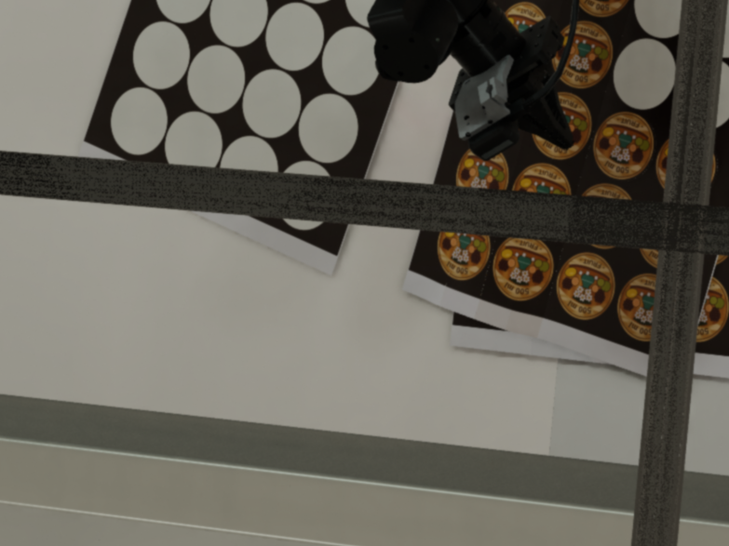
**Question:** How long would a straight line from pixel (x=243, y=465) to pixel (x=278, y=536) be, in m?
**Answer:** Around 0.06 metres, point to point.

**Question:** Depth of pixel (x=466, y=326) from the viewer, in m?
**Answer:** 4.32 metres or so.

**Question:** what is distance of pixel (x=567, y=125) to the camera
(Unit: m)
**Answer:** The depth is 4.16 metres.

